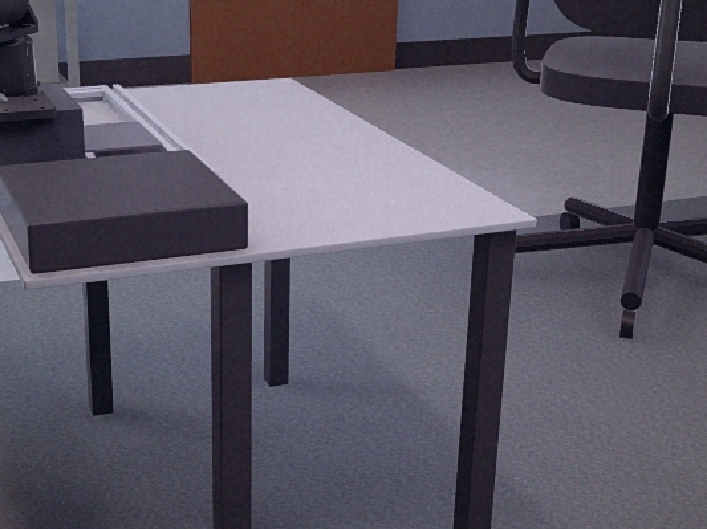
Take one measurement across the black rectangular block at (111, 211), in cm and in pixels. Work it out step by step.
Actual size ≈ 24.7 cm
Opposite edges: (4, 221), (246, 200)
Size in pixels = √((246 − 4)² + (221 − 200)²) = 243 px
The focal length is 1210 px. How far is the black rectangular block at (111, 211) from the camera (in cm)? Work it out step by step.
Distance from the camera = focal length × actual size ÷ size in pixels = 1210 × 24.7 ÷ 243 = 123.0 cm
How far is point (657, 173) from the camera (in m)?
2.493
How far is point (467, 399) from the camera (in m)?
1.423
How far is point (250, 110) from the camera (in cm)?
176.0
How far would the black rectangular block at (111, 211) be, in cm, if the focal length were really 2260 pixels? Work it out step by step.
Distance from the camera = focal length × actual size ÷ size in pixels = 2260 × 24.7 ÷ 243 = 229.7 cm
